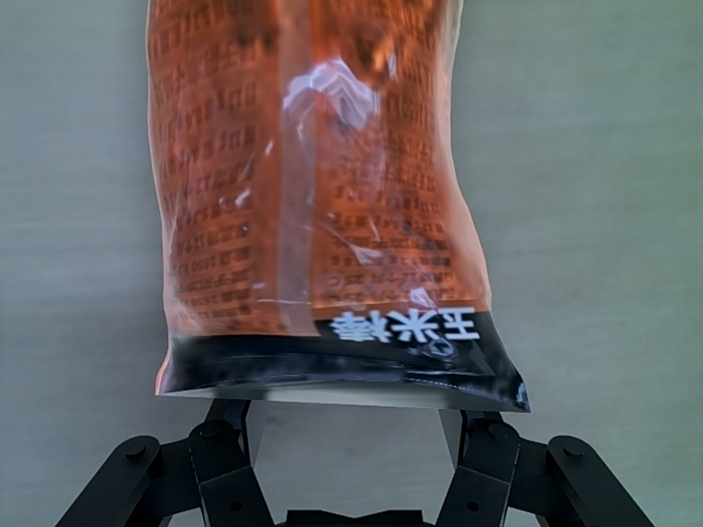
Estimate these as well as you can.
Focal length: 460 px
Query: Work out which of point (29, 135) and point (657, 318) is closer to the camera.
Result: Point (29, 135), I think.
Query: From the camera's viewpoint, is the orange snack bag at (276, 259) closer in than point (565, 57)? Reply YES or NO.
Result: YES
Query: How far is point (151, 137) located from the orange snack bag at (276, 259)?
Result: About 4 cm, straight-line.
